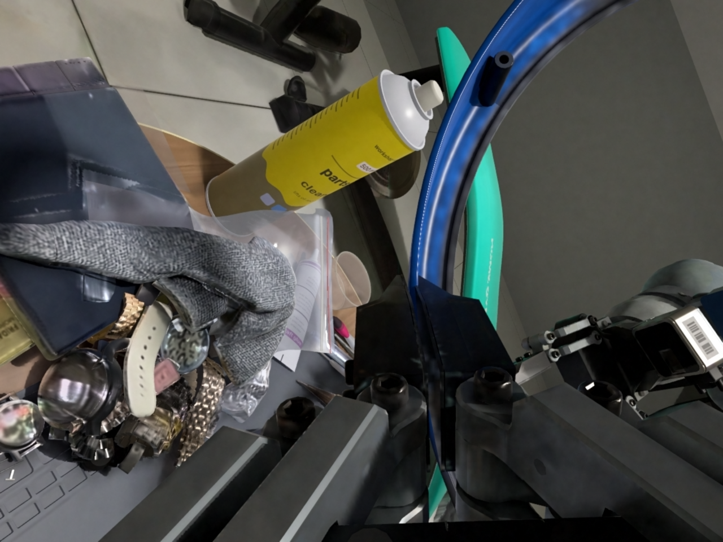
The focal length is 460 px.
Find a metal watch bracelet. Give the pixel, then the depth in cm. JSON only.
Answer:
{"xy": [212, 387], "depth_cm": 34.3}

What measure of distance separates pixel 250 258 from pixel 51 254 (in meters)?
0.119

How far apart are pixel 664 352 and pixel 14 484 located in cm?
43.2

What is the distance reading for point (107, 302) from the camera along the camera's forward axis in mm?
291

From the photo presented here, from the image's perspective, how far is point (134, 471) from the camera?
307 millimetres

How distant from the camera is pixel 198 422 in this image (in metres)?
0.335

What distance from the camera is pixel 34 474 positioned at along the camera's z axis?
0.861 feet

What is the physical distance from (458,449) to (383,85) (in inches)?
12.56

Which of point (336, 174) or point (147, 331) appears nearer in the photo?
point (147, 331)

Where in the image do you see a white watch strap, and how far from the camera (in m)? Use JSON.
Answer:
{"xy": [152, 330], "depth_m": 0.310}

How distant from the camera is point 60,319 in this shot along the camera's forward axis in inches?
10.50

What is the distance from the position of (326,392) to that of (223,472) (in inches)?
17.58

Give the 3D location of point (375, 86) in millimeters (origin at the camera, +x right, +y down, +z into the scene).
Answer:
(10, -137, 343)

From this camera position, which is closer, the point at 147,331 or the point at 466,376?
the point at 466,376

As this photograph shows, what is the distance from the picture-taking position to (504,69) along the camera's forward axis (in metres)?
0.125

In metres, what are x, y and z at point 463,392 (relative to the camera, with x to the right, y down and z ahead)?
(0.014, 0.017, 0.066)

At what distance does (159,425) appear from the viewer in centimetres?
29.4

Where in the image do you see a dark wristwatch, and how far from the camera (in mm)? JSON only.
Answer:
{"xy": [73, 390], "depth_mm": 262}

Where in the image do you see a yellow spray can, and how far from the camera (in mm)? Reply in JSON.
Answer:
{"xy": [273, 180], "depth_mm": 397}

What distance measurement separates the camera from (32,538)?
0.830 ft

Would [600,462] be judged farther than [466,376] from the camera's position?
No
